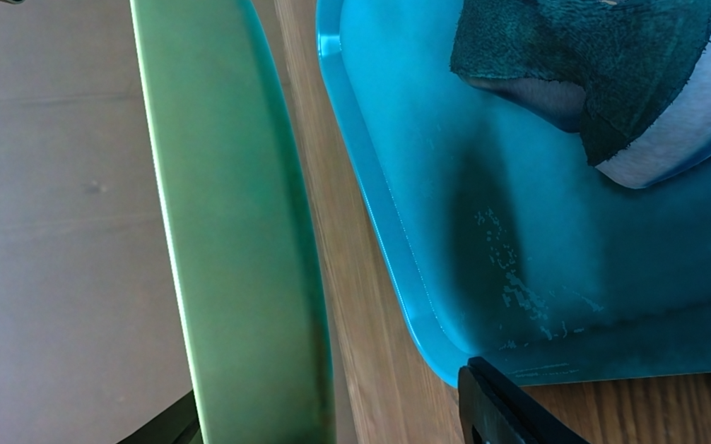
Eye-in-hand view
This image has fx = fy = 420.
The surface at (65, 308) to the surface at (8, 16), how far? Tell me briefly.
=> Straight line: 0.302 meters.
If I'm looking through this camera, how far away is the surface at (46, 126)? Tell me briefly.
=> 0.435 meters from the camera.
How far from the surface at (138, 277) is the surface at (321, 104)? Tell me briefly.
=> 0.270 meters
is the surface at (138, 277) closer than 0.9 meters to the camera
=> yes
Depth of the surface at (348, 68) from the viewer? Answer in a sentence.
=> It's roughly 0.338 meters from the lens.
